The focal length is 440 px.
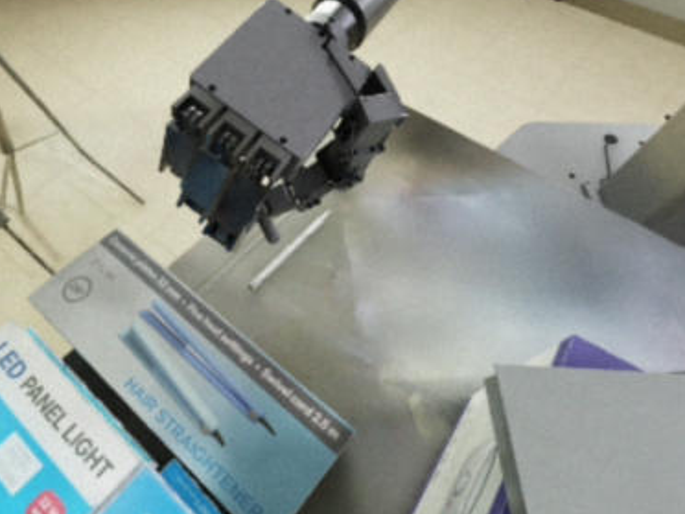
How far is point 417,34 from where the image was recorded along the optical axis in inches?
78.62

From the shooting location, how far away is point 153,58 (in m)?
1.67

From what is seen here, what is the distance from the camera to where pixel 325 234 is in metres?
0.51

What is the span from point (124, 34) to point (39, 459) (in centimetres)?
197.8

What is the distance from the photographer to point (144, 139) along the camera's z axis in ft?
4.71

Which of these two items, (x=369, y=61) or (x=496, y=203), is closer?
(x=496, y=203)

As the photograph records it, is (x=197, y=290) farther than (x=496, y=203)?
No

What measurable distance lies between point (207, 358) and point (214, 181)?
15.2 cm

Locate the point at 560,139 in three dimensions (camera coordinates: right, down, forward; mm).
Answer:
(442, -259, 1097)

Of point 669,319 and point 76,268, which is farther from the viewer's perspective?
point 669,319

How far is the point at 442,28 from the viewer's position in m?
2.04

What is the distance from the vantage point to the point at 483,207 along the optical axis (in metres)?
0.57

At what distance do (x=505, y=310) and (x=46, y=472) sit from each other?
0.44 m

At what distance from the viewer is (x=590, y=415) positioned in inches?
9.93

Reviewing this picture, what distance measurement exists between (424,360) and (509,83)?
67.52 inches

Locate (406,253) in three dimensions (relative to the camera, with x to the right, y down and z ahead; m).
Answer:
(0.057, -0.004, 0.513)

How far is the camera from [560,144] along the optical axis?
108.7 centimetres
